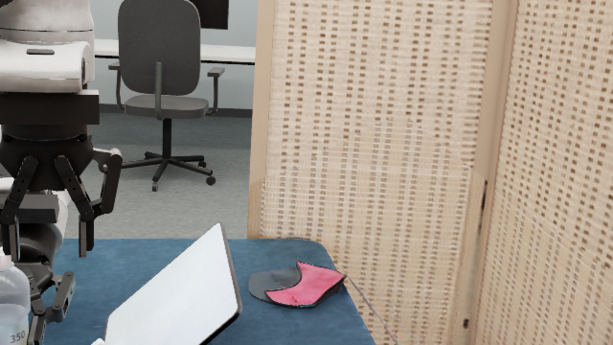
Please report how much more distance separates the camera from pixel 263,186 than from the whiteboard at pixel 203,292.
[A] 35cm [B] 60cm
Answer:
B
For this image, determine the depth of pixel 384,61.
[A] 143cm [B] 217cm
Answer:
A
Range to pixel 259,304?
[A] 263cm [B] 122cm
Answer:
B
